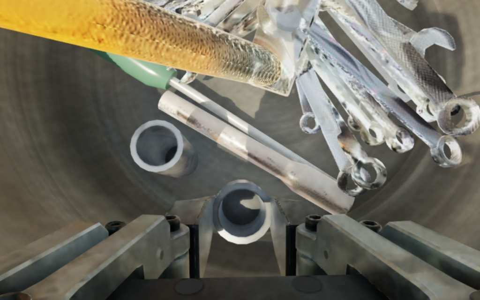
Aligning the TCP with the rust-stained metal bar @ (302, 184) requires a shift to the right.
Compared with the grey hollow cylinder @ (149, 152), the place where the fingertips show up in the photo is lower.
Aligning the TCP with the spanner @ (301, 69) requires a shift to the right.
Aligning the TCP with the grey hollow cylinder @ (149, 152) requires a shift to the left.
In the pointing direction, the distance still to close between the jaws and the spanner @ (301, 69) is 5.0 centimetres.
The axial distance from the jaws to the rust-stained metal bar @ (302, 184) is 5.7 centimetres.
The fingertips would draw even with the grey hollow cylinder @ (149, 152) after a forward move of 2.4 centimetres.
